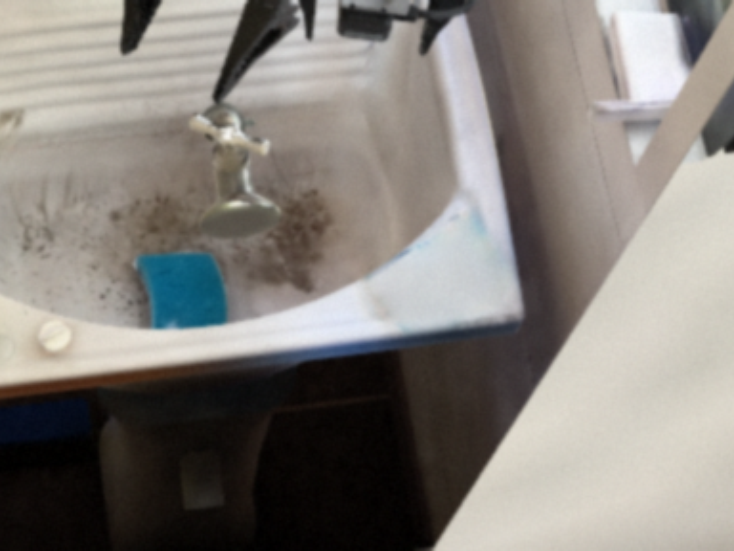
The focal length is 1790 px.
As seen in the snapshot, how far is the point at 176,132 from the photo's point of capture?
1.694 meters

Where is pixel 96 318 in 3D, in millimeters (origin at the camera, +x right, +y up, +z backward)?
(-264, -42, -1749)

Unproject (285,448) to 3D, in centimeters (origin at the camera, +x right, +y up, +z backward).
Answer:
(-10.9, -23.2, -240.1)

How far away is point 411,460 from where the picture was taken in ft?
7.680

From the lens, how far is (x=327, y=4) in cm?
163.6

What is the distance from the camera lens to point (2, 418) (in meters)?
2.278

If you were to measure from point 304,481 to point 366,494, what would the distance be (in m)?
0.083

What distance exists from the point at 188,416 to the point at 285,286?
161 mm

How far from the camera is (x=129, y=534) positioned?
2.220 metres

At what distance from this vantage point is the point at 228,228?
1.229 meters

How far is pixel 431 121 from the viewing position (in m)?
1.621

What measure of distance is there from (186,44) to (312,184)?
9.69 inches

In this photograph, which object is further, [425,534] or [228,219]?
[425,534]

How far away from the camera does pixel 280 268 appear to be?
1792 mm

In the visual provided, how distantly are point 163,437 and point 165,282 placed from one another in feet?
0.539

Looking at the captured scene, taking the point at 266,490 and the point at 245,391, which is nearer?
the point at 245,391
